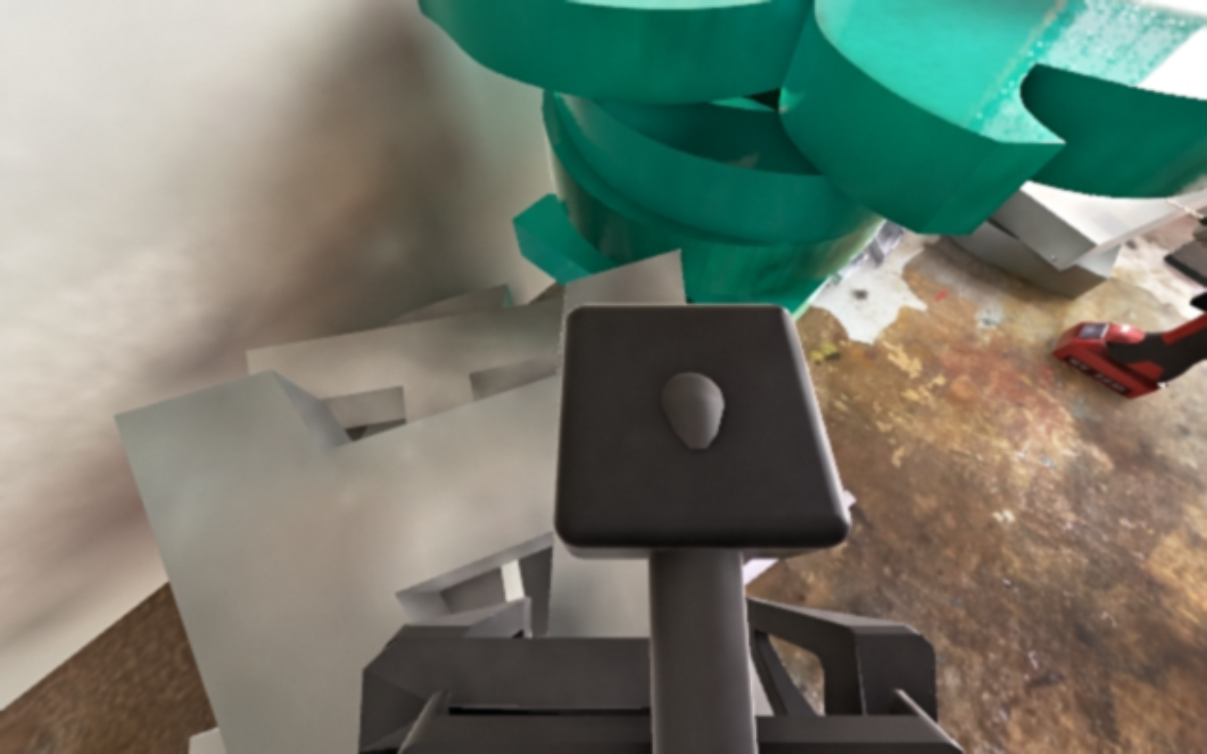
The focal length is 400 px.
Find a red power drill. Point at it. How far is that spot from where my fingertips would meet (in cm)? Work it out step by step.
Where the fingertips would meet: pixel (635, 612), depth ≈ 17.0 cm
Red power drill: pixel (1155, 355), depth ≈ 50.3 cm
Forward = object depth − fingertip depth = 50.3 − 17.0 = 33.3 cm
Right of the fingertips ≈ 67.9 cm
Down from the fingertips ≈ -12.7 cm
Straight-line distance = √(forward² + right² + down²) = √(33.3² + 67.9² + (-12.7)²) = 76.7 cm
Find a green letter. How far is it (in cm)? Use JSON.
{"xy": [677, 164], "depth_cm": 24.5}
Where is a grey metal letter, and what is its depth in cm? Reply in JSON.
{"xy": [1072, 281], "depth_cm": 60.0}
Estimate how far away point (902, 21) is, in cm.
20.8
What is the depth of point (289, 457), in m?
0.200
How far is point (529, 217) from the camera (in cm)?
42.6
